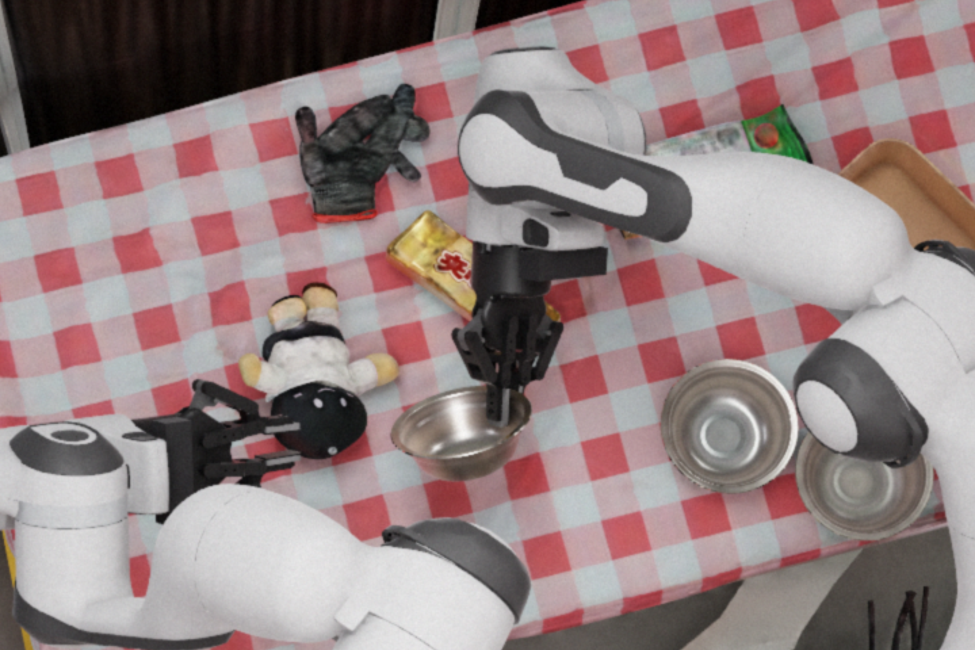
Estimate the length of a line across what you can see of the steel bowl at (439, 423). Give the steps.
Actual span: about 12.4 cm
Edge pixels: (399, 450), (530, 417)
Apparent span = sqrt((530 - 399)^2 + (450 - 417)^2) = 135 px
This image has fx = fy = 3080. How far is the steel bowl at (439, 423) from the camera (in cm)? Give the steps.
Depth = focal length * actual span / apparent span = 3080 * 12.4 / 135 = 282.9 cm
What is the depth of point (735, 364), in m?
2.995
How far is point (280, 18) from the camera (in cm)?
328.9
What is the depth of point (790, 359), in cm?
304.2
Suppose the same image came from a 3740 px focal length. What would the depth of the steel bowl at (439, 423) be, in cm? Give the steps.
Depth = focal length * actual span / apparent span = 3740 * 12.4 / 135 = 343.5 cm
